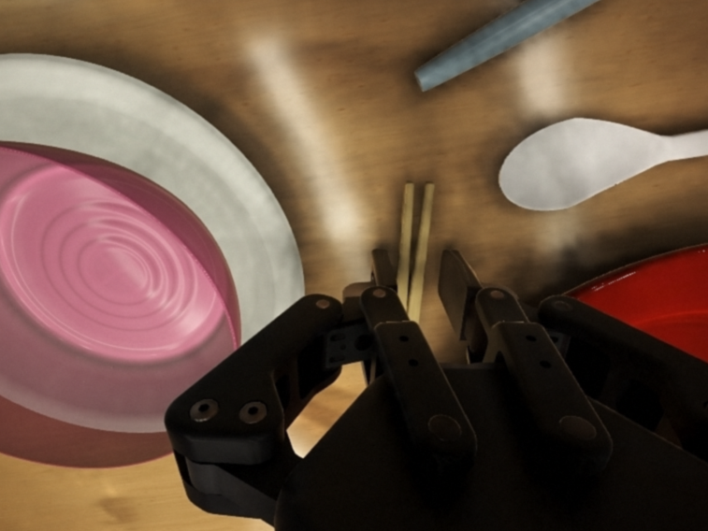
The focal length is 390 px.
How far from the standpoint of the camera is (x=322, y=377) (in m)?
0.120

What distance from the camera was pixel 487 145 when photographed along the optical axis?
5.81 inches

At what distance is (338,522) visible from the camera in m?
0.061

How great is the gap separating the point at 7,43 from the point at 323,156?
11.0cm

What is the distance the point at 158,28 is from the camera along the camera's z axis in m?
0.128

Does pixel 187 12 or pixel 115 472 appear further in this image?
pixel 115 472

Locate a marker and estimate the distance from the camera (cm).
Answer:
(473,48), 12.4 cm

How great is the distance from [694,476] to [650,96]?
0.429 ft

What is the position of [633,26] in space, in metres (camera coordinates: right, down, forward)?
(0.095, -0.081, 0.131)

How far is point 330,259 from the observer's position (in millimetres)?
167

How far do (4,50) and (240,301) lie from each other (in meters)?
0.118

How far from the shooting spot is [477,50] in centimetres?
12.5

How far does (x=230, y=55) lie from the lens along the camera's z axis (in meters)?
0.132

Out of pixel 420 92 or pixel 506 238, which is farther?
pixel 506 238

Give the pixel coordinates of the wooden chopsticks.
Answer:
(425, 216)

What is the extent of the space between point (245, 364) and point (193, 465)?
0.89 inches

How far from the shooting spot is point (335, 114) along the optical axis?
0.464ft

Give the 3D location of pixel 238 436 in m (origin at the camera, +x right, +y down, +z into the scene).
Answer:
(-0.022, 0.033, 0.074)

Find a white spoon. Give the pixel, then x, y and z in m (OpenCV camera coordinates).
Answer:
[548, 173], at (0.075, -0.035, 0.149)

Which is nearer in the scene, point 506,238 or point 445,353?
point 506,238
